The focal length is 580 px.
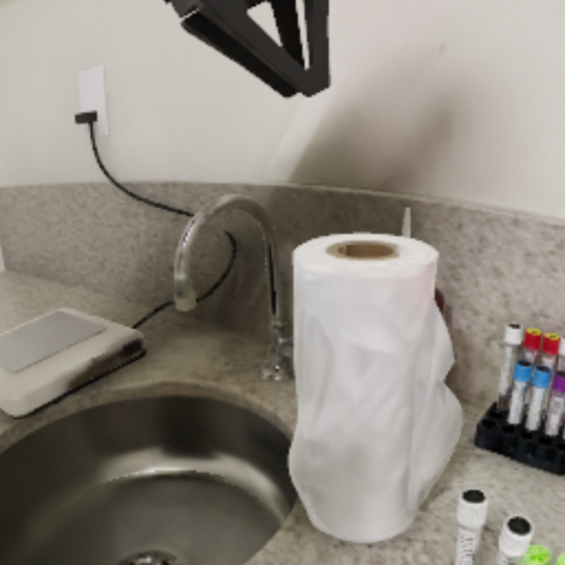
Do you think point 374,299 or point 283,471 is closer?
point 374,299

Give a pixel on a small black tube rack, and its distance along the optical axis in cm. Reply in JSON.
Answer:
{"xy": [552, 446], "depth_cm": 43.8}

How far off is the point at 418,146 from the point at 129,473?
504 millimetres

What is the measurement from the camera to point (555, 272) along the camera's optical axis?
47.1cm

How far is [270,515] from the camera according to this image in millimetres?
595

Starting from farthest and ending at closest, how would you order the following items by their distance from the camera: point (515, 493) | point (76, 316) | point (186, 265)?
point (76, 316)
point (186, 265)
point (515, 493)

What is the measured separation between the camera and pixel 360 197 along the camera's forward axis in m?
0.591

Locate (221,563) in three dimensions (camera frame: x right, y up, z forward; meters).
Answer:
(-0.069, -0.284, 0.539)

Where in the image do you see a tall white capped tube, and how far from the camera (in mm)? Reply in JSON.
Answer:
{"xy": [510, 544], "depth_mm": 240}

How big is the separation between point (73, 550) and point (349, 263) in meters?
0.472

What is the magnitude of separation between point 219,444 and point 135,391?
4.66 inches

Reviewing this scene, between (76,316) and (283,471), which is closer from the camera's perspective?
(283,471)

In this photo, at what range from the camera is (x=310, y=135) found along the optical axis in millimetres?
635

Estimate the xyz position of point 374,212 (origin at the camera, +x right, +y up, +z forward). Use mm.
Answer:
(91, 73, 585)

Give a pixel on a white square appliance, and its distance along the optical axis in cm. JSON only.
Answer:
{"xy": [14, 360], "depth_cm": 66.8}

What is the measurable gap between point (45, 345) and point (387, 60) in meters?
0.520

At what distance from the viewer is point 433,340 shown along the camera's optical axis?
0.356m

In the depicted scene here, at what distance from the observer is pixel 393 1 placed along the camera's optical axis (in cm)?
52.6

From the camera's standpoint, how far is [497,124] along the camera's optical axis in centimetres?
49.2

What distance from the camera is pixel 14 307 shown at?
0.983 metres
